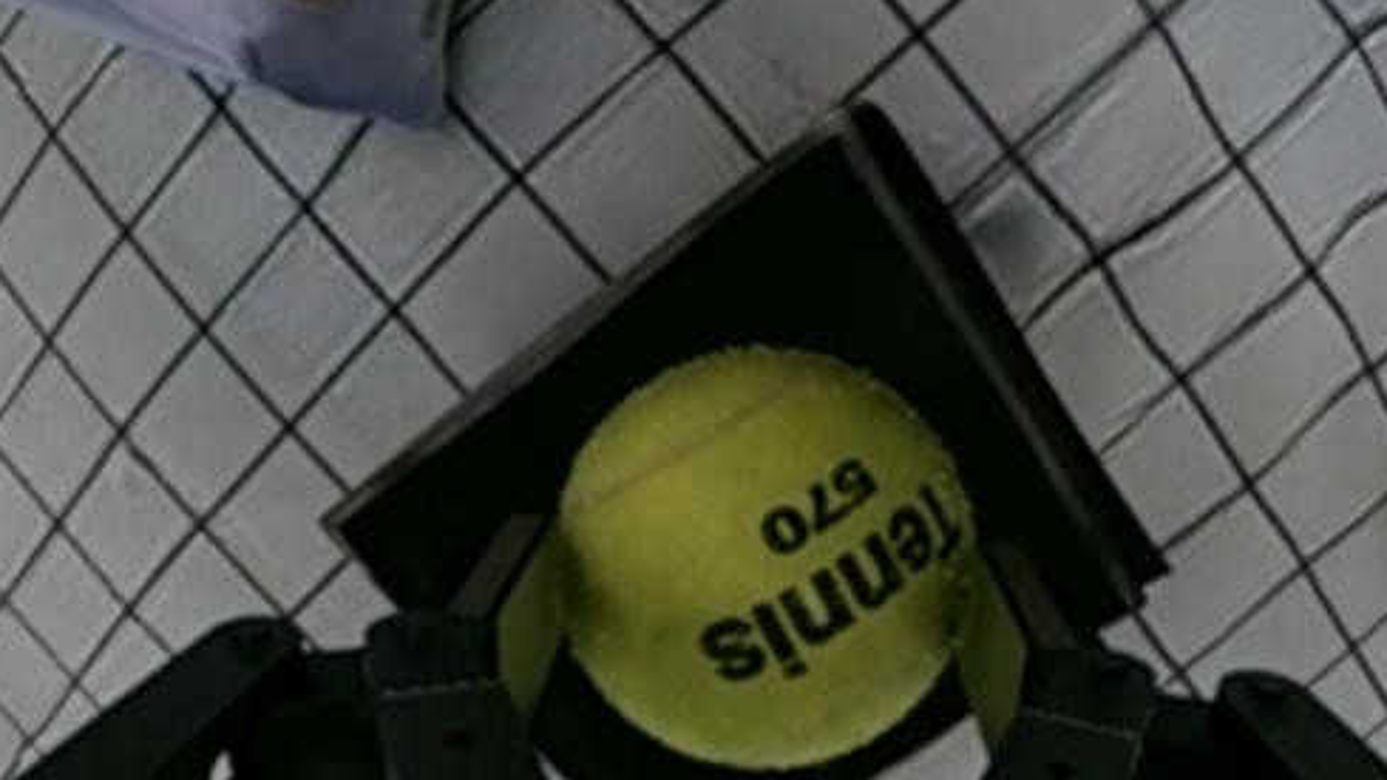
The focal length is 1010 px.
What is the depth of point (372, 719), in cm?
10.0
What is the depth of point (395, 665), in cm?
9.8
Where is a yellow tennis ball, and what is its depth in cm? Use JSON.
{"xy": [843, 574], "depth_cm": 13.0}
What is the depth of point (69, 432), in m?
0.253
